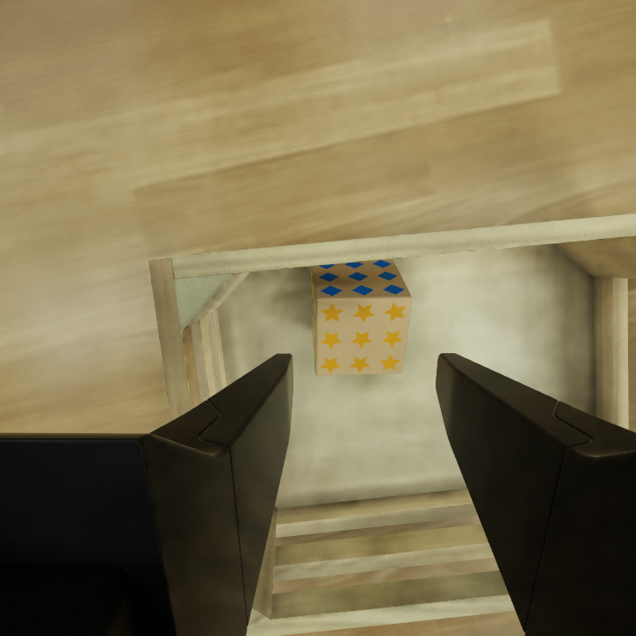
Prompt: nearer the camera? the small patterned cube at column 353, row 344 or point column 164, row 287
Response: point column 164, row 287

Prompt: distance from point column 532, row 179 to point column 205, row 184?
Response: 12.7 cm

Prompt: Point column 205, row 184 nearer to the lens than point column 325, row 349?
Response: no

